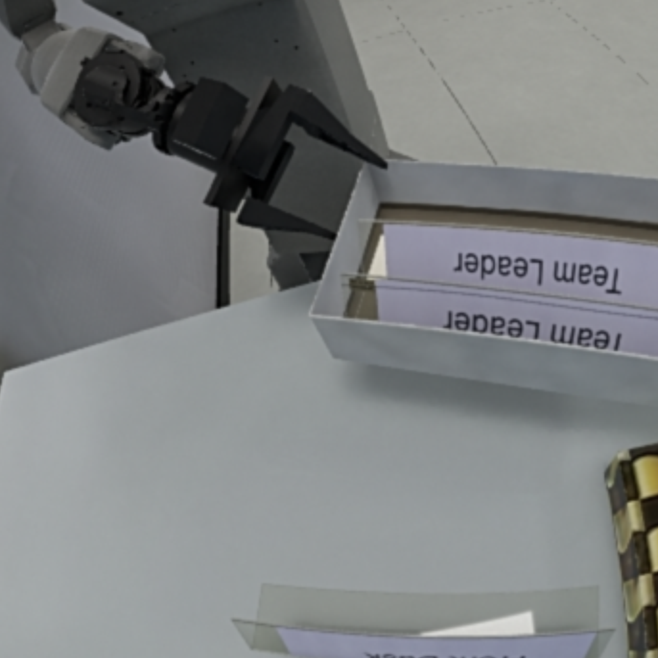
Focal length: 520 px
please estimate depth for point (497, 346)
A: 48 cm
B: 28 cm
Answer: B
Which is the more faraway one, the clear name plate at pixel (300, 612) or point (142, 27)?
A: point (142, 27)
B: the clear name plate at pixel (300, 612)
Answer: A
Find which of point (290, 185) and point (277, 54) lies farther from the camera.
A: point (277, 54)
B: point (290, 185)
Answer: B
What's the range from the camera to point (315, 66)?
A: 49 cm
B: 10 cm
C: 23 cm
Answer: A
Which is at a greater distance from the camera, point (162, 47) or point (309, 148)?
A: point (162, 47)
B: point (309, 148)
Answer: B
What's the as-the-crow-flies distance from the clear name plate at pixel (300, 612) to point (497, 346)?
A: 12 cm
B: 24 cm
Answer: B
